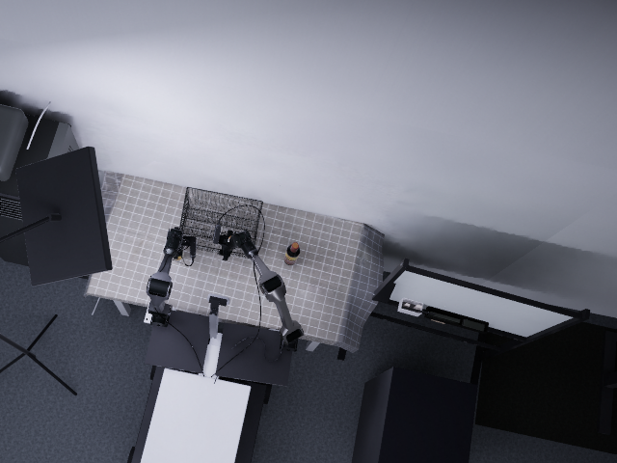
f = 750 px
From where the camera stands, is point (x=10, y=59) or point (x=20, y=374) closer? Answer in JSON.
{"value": "point (x=10, y=59)"}
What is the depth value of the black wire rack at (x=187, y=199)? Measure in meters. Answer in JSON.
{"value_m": 3.54}
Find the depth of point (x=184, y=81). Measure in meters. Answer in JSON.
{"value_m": 2.65}
